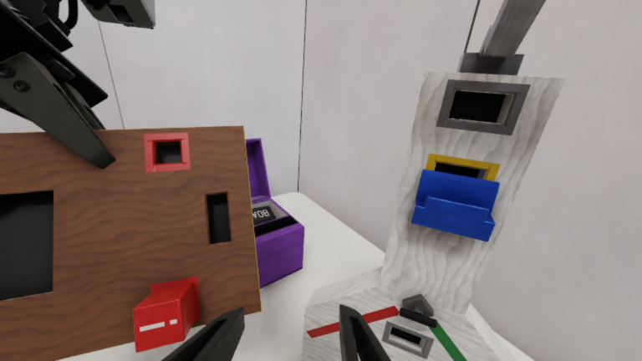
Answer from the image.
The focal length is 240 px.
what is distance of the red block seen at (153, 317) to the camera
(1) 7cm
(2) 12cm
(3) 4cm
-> (2) 12cm
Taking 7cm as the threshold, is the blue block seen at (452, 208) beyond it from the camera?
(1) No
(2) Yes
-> (2) Yes
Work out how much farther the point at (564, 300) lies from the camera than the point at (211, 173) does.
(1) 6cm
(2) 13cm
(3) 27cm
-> (2) 13cm
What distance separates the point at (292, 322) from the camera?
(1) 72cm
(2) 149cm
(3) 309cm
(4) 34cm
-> (4) 34cm
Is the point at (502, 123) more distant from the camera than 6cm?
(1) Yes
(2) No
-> (1) Yes
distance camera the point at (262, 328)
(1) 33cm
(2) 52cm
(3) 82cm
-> (1) 33cm
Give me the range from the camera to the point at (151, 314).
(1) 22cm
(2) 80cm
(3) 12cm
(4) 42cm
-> (3) 12cm
